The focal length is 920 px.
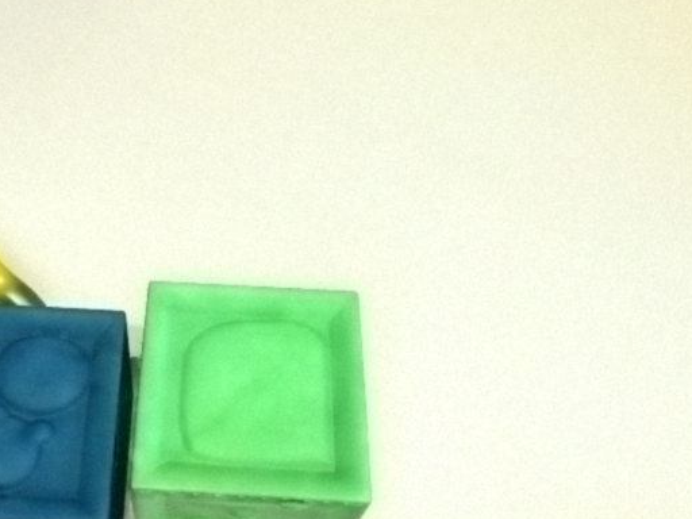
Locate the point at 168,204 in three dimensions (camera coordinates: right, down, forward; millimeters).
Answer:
(-62, -19, 309)

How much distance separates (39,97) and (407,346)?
159 millimetres

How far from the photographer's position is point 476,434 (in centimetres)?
28.8

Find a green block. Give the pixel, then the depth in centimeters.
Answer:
(218, 475), 21.5 centimeters

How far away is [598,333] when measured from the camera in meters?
0.312

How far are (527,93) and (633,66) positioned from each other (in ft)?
0.151

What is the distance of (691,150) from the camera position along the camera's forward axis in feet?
1.173

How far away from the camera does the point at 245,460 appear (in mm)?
219

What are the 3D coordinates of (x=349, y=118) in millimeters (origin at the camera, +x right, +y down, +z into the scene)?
(0, -53, 341)

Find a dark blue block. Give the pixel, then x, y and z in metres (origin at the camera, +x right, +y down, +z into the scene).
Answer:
[7,408], at (-0.081, 0.036, 0.214)

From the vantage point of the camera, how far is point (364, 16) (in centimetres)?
36.9

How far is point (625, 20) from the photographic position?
0.388 metres

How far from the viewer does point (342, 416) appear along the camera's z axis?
0.746ft

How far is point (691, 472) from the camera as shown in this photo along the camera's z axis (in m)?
0.294
